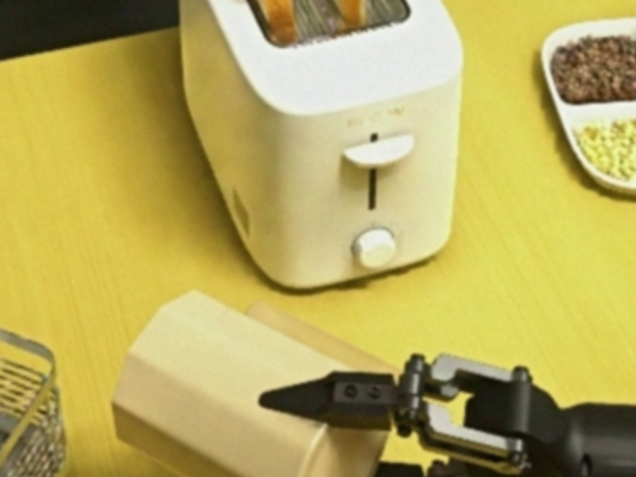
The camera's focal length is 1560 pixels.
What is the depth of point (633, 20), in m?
1.135
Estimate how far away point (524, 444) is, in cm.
63.8
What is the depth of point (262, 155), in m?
0.911
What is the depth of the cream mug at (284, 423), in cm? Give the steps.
Physical span ≈ 12.6 cm
Opposite edges: (130, 347), (375, 469)
Span in pixels = sqrt((375 - 130)^2 + (469 - 347)^2) = 274 px
Distance = focal length * physical span / span in pixels = 1560 * 12.6 / 274 = 71.7 cm
